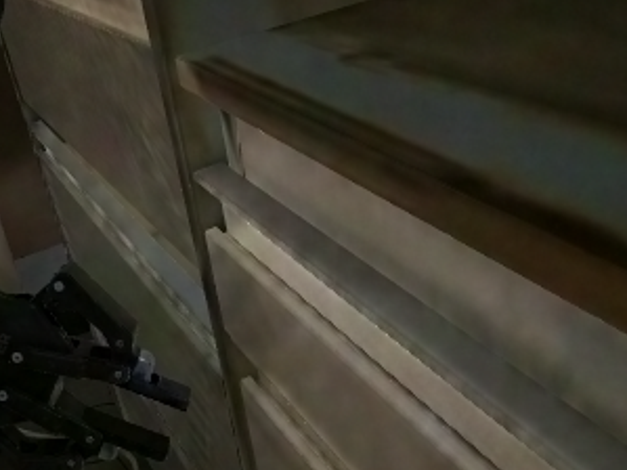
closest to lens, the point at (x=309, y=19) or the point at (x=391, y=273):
the point at (x=391, y=273)
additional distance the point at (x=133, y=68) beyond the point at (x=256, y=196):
10 cm
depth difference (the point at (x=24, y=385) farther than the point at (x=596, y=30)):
8 cm
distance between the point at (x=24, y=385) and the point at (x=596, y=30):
34 cm
